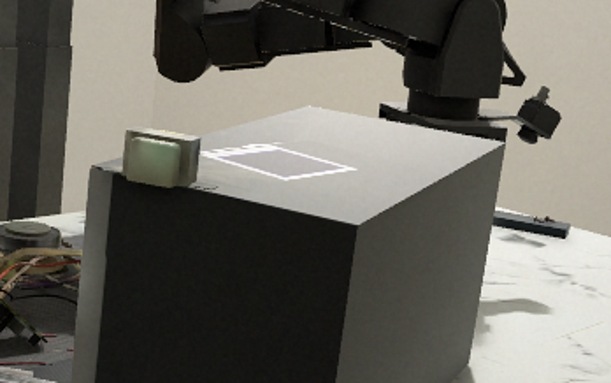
Along the optical axis, what's the offset from the black speaker cabinet at (216, 380) to the black cover at (524, 224)? Measure in millimeters. 664 millimetres
So how far away from us is the spot at (197, 264) in this picture? Measure in millimeters. 579 millimetres
What's the range from the camera to the spot at (411, 97)? Measure in millimeters. 984 millimetres
Tell me whether the spot at (590, 322) is closer to the camera than the spot at (48, 136). Reply YES or NO. YES
Need depth of the spot at (503, 318) from the camera. Measure in millimeters. 954 millimetres
which is nearer, the spot at (32, 90) or the spot at (406, 23) the spot at (406, 23)
